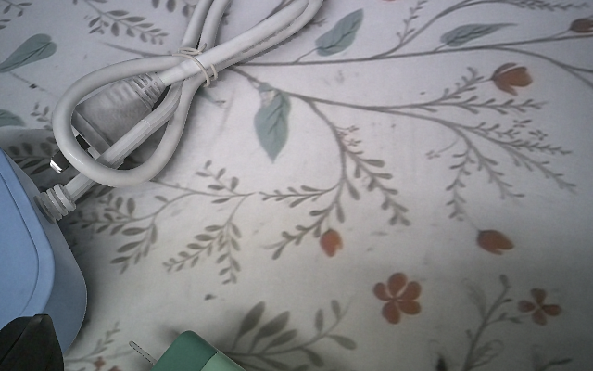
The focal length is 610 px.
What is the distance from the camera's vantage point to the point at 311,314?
211 mm

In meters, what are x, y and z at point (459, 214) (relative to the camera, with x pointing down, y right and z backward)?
(0.011, 0.059, -0.223)

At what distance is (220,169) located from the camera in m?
0.247

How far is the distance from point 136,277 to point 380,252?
9.0 cm

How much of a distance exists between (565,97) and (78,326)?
202 millimetres

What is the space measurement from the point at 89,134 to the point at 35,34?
0.098 meters

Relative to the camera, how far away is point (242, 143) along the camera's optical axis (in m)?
0.252

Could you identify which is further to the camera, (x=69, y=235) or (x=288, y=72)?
(x=288, y=72)

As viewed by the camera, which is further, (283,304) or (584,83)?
(584,83)

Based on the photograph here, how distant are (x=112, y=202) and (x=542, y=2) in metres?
0.203

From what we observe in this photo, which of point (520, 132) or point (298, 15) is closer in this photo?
point (520, 132)

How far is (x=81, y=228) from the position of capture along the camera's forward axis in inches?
9.48

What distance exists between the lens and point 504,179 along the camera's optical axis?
22.8 centimetres

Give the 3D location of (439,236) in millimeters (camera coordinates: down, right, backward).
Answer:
(18, 51, -220)

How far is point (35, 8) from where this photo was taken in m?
0.311

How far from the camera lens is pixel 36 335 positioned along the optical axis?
0.094m

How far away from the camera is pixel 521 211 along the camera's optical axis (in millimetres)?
220
